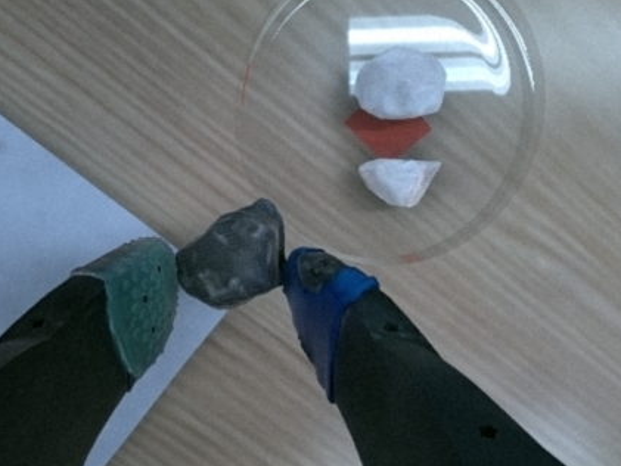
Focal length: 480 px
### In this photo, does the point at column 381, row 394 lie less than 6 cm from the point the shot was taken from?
No.

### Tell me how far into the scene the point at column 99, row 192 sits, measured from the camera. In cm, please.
15.4 cm.

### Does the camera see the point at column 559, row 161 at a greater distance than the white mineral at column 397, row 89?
Yes.

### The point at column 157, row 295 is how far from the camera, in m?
0.098 m.

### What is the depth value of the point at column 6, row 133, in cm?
14.8 cm.

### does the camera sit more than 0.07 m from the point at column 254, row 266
Yes.

